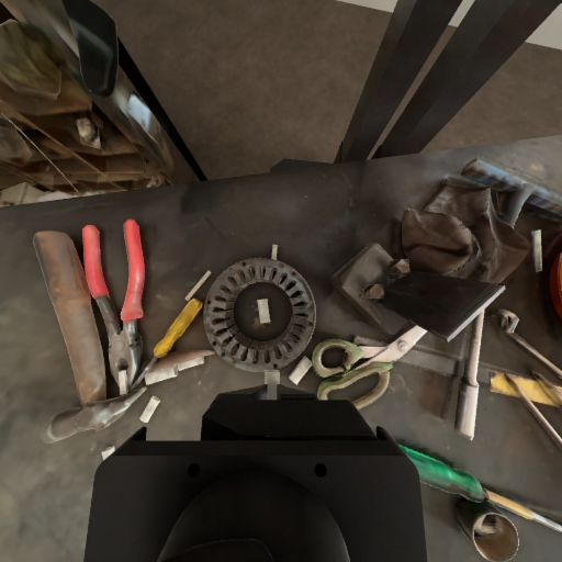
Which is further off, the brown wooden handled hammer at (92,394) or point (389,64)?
point (389,64)
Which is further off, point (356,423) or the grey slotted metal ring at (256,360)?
grey slotted metal ring at (256,360)
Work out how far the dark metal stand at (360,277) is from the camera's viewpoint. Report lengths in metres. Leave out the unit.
0.199
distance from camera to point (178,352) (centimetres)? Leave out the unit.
20.4
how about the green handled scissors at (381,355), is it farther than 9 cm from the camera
yes
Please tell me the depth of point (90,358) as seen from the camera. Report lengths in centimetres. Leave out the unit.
19.2
